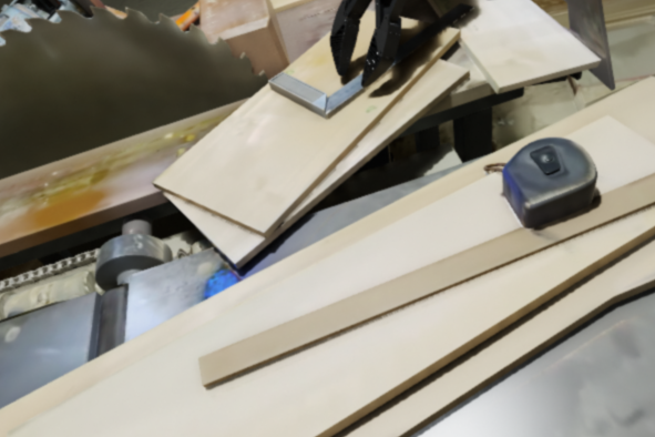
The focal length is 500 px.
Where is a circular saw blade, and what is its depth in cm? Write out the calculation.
Location: (185, 74)
Edges: (72, 11), (115, 141)
Apparent span = sqrt((115 - 72)^2 + (141 - 11)^2) = 137 px
Real span: about 20.8 cm
Depth = focal length * real span / apparent span = 500 * 20.8 / 137 = 75.9 cm
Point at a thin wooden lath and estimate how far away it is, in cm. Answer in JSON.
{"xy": [361, 310], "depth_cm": 47.2}
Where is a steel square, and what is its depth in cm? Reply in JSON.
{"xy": [277, 82], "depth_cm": 73.7}
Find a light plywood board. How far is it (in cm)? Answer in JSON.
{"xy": [441, 75], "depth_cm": 71.2}
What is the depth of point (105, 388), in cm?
48.3
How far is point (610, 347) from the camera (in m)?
0.449
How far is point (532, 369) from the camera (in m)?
0.451
